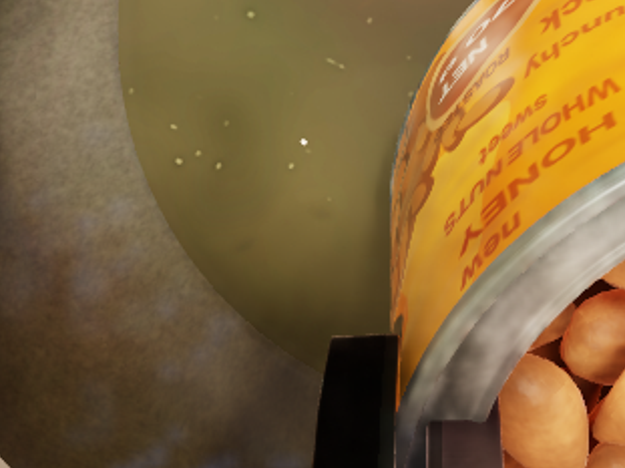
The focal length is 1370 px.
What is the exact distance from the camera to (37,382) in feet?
0.733

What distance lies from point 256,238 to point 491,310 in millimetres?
126

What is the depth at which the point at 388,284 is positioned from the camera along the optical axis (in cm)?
24.2

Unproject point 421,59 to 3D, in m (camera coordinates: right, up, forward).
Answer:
(0.018, 0.028, 0.222)

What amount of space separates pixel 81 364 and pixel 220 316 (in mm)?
27

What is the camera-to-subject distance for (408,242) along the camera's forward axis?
146mm

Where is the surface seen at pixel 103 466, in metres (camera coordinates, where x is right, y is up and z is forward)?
(-0.035, -0.039, 0.229)

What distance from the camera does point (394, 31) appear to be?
0.722 ft

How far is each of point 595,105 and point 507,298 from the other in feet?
0.064

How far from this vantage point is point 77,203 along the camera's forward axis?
228 millimetres

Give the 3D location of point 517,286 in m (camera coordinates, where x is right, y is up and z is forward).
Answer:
(0.017, -0.004, 0.115)

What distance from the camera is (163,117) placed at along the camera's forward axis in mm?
229

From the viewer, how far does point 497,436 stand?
0.391 ft

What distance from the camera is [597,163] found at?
112 millimetres

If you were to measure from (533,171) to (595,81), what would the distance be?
1.1 cm

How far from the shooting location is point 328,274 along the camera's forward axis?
0.242 meters
